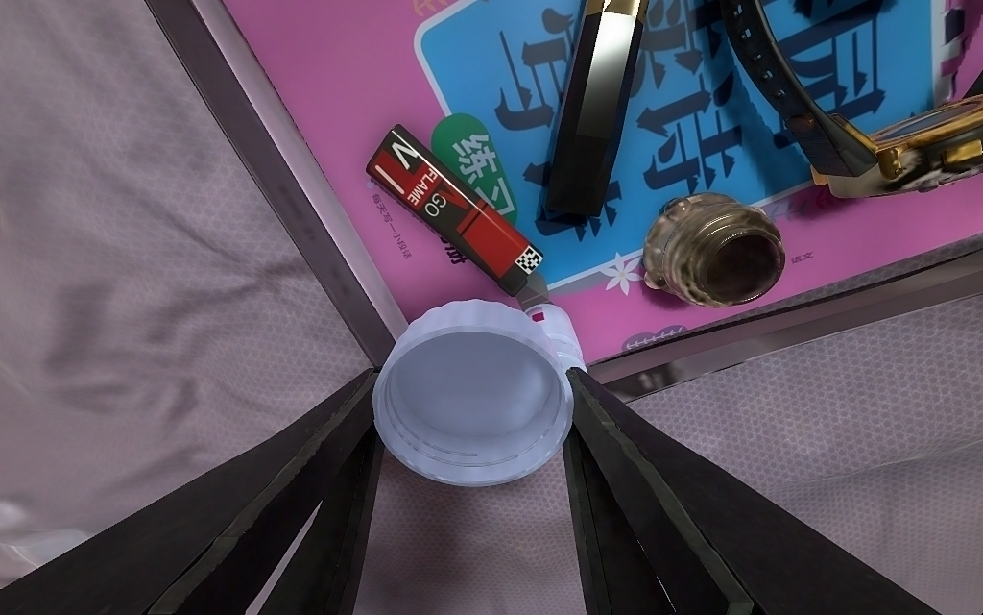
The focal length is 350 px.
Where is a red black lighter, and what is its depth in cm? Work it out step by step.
Location: (445, 209)
Edges: (379, 145), (528, 275)
Size in the image = √((528 - 379)² + (275 - 145)²) = 198 px
True size ≈ 8.0 cm
Distance = focal length × true size / size in the image = 350 × 8.0 / 198 = 14.1 cm
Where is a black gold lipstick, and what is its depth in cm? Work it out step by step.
Location: (584, 112)
Edges: (563, 98), (626, 111)
Size in the image = √((626 - 563)² + (111 - 98)²) = 64 px
True size ≈ 2.3 cm
Distance = focal length × true size / size in the image = 350 × 2.3 / 64 = 12.6 cm
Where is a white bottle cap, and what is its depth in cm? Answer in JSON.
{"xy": [499, 400], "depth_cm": 10.5}
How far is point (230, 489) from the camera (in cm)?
4.8
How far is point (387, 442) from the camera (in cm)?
9.0
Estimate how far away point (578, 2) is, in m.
0.12
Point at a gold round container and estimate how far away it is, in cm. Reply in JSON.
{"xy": [735, 268], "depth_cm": 14.2}
